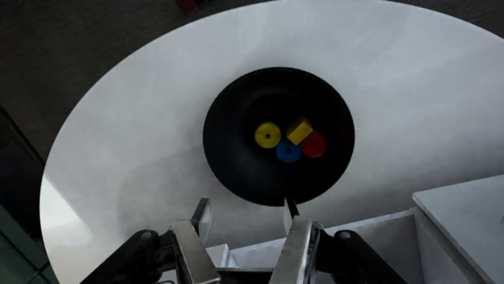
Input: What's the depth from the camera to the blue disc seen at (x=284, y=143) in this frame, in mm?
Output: 321 mm
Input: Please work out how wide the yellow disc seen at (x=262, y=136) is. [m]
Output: 0.035 m
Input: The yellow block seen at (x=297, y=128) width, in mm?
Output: 37 mm
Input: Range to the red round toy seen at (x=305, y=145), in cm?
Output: 31.5 cm
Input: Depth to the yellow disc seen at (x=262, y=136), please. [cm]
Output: 32.0 cm
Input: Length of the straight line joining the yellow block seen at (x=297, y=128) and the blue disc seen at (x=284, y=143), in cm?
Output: 3.7 cm
